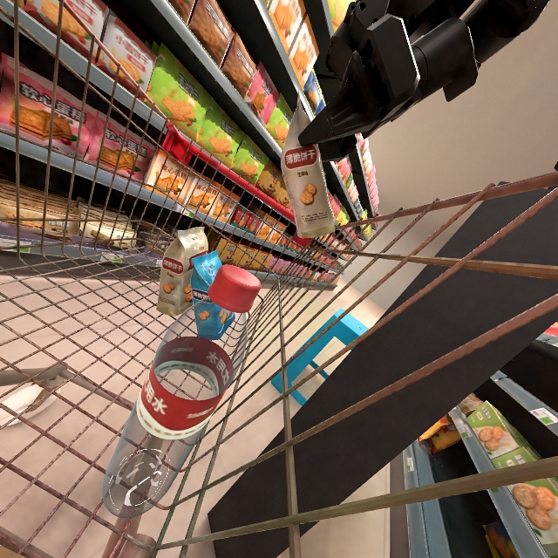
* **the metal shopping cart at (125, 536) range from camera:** 6.6 in
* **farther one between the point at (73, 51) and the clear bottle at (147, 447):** the point at (73, 51)
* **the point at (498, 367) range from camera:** 9.6 in
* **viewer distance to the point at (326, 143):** 11.7 in
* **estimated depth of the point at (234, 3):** 33.3 in
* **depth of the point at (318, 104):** 50.7 in
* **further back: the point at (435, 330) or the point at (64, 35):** the point at (64, 35)
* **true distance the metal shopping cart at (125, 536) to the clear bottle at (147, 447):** 4.4 in
